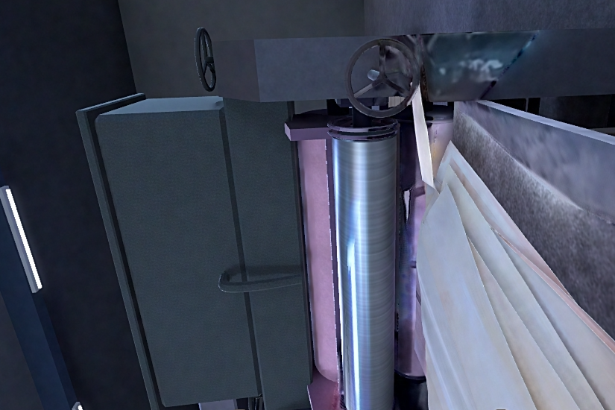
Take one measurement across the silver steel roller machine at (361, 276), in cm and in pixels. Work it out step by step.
Actual size ≈ 18.9 cm
Opposite edges: (338, 276), (395, 276)
Apparent size = 395 − 338 = 57 px
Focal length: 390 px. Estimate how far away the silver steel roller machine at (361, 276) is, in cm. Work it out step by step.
Depth = focal length × actual size / apparent size = 390 × 18.9 / 57 = 129.3 cm
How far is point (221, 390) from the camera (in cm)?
159.4
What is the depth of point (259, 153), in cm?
129.4
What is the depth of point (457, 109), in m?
1.085
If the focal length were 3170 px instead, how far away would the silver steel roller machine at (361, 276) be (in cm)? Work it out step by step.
Depth = focal length × actual size / apparent size = 3170 × 18.9 / 57 = 1051.1 cm
